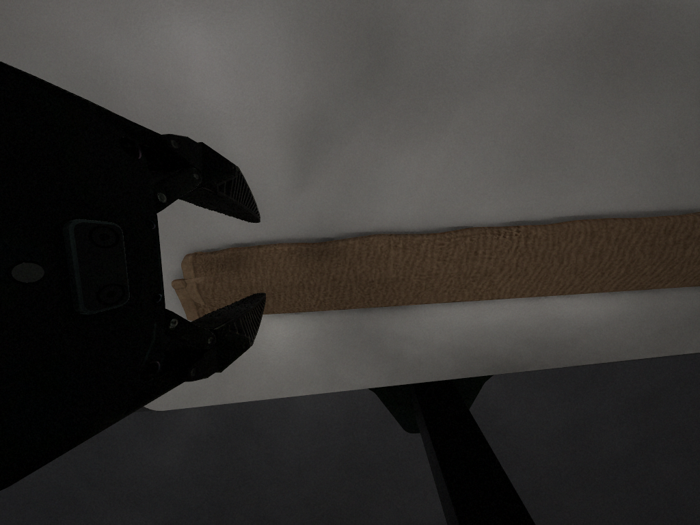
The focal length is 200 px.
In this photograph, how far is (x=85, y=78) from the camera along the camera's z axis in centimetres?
20.7

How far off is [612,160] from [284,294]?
14.95 inches

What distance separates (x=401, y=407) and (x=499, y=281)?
87.2cm

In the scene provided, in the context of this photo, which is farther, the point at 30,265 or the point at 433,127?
the point at 433,127

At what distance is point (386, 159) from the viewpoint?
0.216 meters

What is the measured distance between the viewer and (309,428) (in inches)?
51.38

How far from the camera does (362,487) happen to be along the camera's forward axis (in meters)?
1.400

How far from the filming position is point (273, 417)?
1.295 m

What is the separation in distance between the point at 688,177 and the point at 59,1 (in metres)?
0.652

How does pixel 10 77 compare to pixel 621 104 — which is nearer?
pixel 10 77

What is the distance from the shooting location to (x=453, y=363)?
27.1 centimetres

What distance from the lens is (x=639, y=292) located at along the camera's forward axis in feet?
0.794

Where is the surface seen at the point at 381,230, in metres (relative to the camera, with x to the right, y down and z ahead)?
(0.037, -0.037, 0.233)

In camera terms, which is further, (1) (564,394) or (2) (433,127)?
(1) (564,394)

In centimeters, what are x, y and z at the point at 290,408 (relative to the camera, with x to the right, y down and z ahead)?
(-37.7, 92.0, 127.5)

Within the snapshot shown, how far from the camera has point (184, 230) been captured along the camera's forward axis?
240 mm

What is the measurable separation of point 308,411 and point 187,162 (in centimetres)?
154.9

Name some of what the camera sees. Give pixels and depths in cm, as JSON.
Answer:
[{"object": "brown towel", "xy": [459, 279], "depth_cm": 22.5}]
